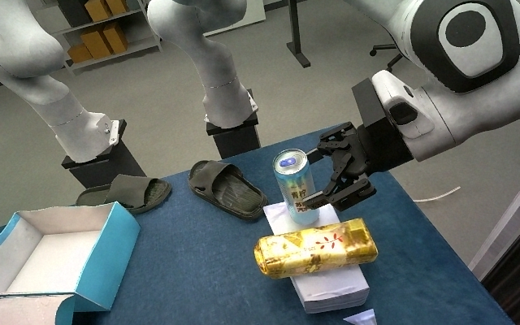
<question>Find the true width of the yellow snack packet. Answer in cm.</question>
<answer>6.5 cm.</answer>
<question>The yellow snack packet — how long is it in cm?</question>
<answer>17.9 cm.</answer>
